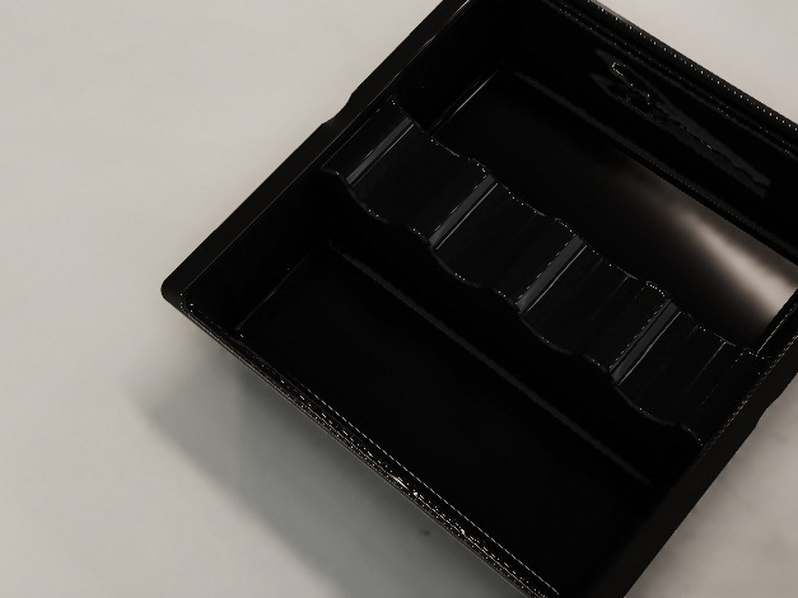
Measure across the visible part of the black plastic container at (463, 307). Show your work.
Actual size ≈ 15.3 cm
Edges: (370, 469), (690, 58)
Size in the image = √((690 − 370)² + (469 − 58)²) = 521 px
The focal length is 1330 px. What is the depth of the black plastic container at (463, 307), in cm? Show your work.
Depth = focal length × actual size / size in the image = 1330 × 15.3 / 521 = 39.1 cm
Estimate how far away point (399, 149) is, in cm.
39.5
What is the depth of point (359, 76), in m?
0.44
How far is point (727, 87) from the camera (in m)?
0.38
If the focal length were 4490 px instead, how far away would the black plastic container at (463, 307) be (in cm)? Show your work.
Depth = focal length × actual size / size in the image = 4490 × 15.3 / 521 = 131.9 cm
